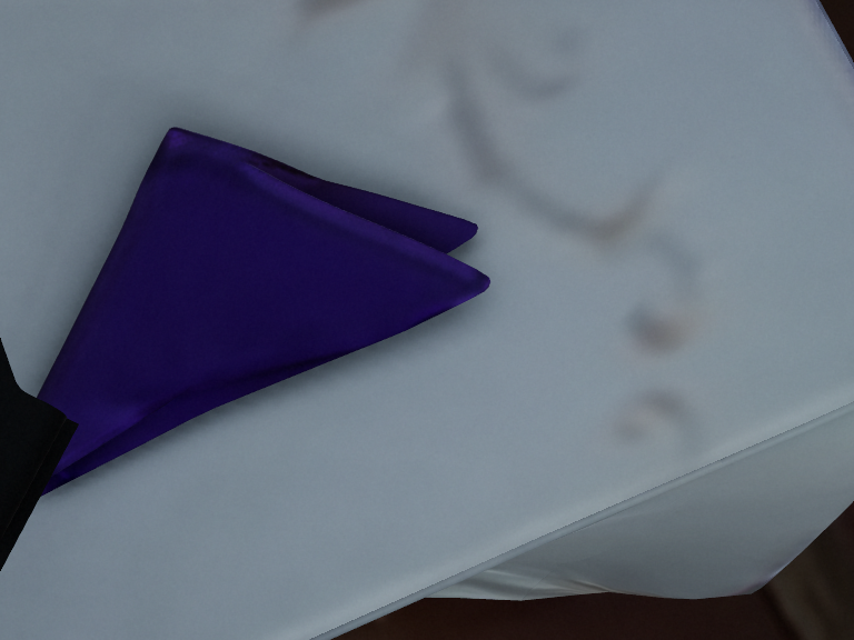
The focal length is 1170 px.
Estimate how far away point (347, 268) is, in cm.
49.8
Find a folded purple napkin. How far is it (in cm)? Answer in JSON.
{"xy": [191, 255], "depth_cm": 49.5}
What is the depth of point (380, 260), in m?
0.500
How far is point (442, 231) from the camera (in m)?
0.523
